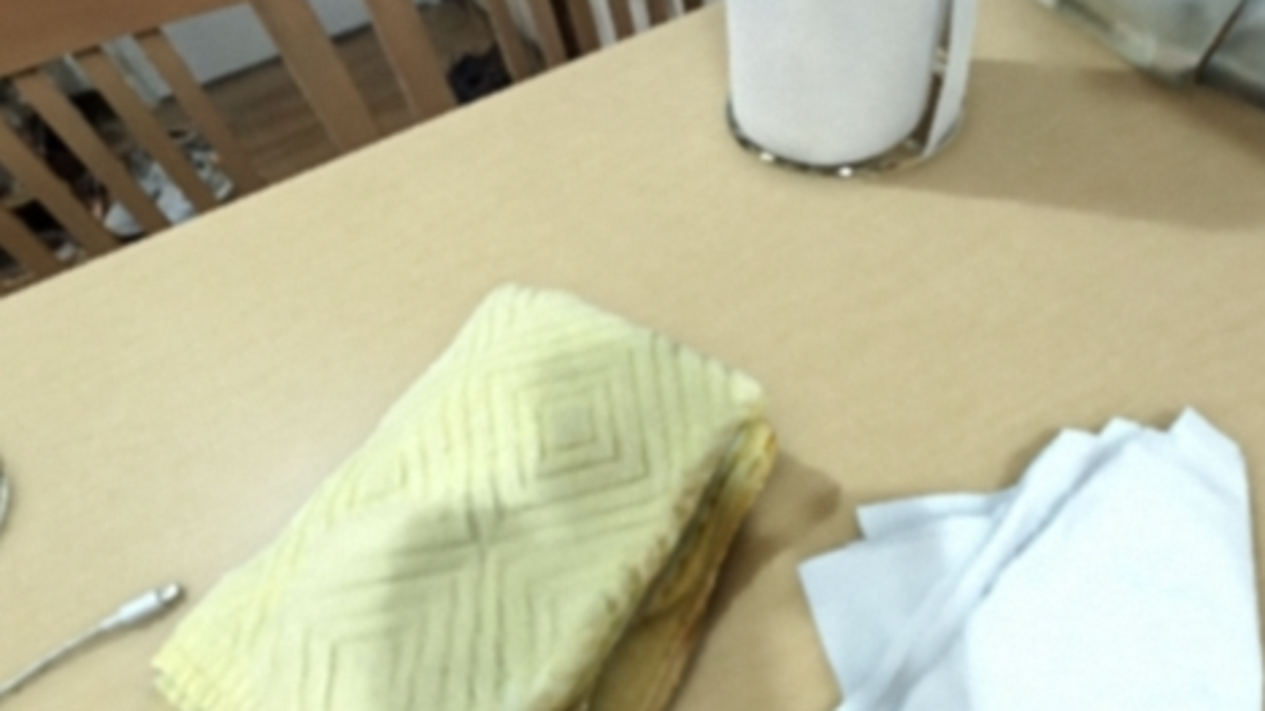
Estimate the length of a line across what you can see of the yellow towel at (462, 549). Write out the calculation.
True size ≈ 16.8 cm
Edges: (346, 460), (664, 706)
Size in the image = sqrt((664 - 346)^2 + (706 - 460)^2) = 402 px
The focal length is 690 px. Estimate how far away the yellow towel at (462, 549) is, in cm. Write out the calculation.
Depth = focal length * true size / size in the image = 690 * 16.8 / 402 = 28.8 cm
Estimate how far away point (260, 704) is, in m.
0.24
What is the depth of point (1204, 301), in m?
0.35
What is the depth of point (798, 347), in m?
0.36
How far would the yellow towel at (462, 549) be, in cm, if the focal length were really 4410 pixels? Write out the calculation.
Depth = focal length * true size / size in the image = 4410 * 16.8 / 402 = 184.3 cm
